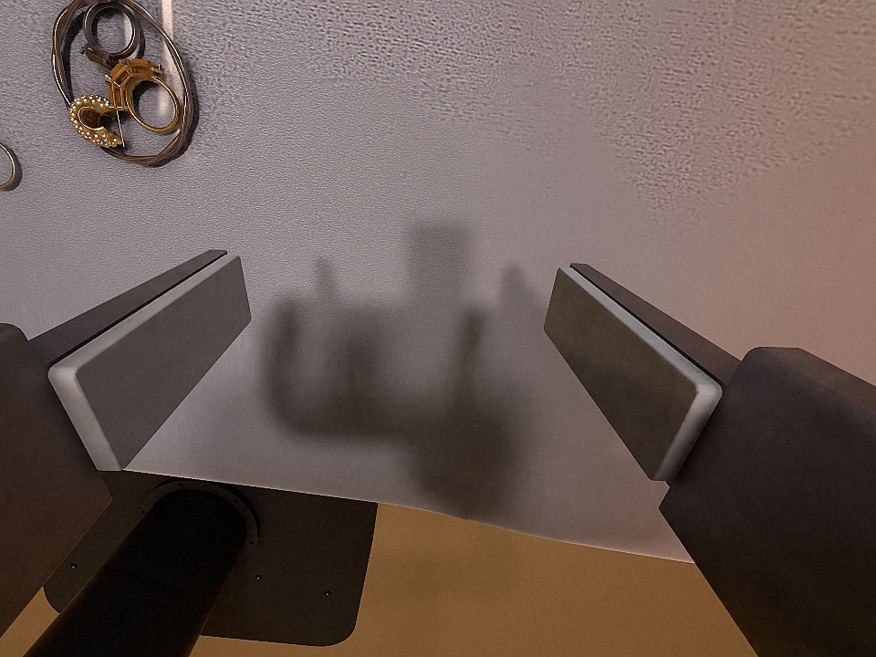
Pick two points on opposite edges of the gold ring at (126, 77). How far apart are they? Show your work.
Physical size ≈ 2.3 cm
Edge pixels: (132, 116), (161, 65)
Apparent size = sqrt((161 - 132)^2 + (116 - 65)^2) = 59 px
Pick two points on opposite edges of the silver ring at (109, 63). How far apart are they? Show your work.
Physical size ≈ 2.4 cm
Edge pixels: (90, 61), (126, 7)
Apparent size = sqrt((126 - 90)^2 + (61 - 7)^2) = 65 px
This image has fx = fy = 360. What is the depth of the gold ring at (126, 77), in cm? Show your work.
Depth = focal length * physical size / apparent size = 360 * 2.3 / 59 = 14.0 cm
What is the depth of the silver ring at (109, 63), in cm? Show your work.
Depth = focal length * physical size / apparent size = 360 * 2.4 / 65 = 13.3 cm
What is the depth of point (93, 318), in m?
0.053
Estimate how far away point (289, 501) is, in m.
0.593
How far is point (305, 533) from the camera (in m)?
0.615
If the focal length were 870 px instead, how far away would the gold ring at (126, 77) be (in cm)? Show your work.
Depth = focal length * physical size / apparent size = 870 * 2.3 / 59 = 33.9 cm
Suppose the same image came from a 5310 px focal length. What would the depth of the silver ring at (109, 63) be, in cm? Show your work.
Depth = focal length * physical size / apparent size = 5310 * 2.4 / 65 = 196.1 cm
